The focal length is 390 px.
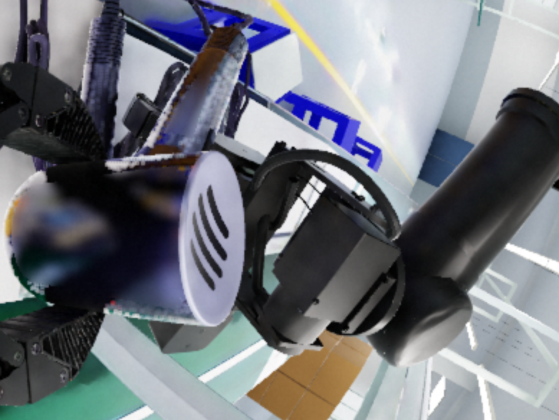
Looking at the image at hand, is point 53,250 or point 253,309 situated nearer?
point 53,250

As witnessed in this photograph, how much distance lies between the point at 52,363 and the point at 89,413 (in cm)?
61.2

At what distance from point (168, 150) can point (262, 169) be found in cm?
7.3

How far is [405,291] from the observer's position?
0.24 metres

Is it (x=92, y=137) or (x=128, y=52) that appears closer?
(x=92, y=137)

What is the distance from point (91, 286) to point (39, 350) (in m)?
0.03

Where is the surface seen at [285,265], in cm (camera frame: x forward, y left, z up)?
(22.4, -0.4, -3.2)

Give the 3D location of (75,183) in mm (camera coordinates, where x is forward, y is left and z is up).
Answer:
(135, 79, 11)

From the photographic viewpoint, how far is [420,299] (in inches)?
9.15

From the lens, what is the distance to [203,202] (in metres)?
0.15

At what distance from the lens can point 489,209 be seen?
245 millimetres

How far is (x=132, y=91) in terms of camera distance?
0.38m

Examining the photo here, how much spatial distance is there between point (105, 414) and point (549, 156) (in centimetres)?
79.5

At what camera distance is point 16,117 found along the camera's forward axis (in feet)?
0.33

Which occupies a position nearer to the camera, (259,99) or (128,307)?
(128,307)

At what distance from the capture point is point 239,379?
1.30 meters

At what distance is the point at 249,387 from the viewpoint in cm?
151.9
